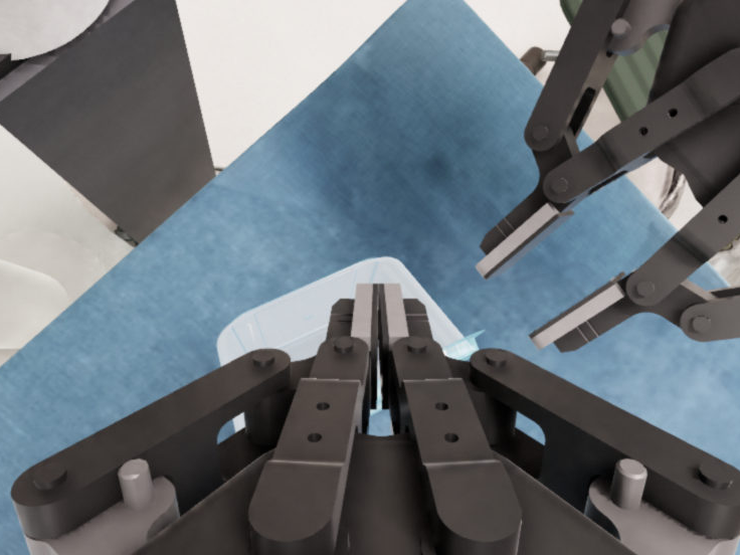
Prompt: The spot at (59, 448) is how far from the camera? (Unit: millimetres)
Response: about 318 millimeters

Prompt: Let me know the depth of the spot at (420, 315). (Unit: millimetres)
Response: about 163 millimeters

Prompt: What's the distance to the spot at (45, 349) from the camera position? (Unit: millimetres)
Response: about 322 millimeters

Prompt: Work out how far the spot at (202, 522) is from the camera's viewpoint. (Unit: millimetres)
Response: about 88 millimeters

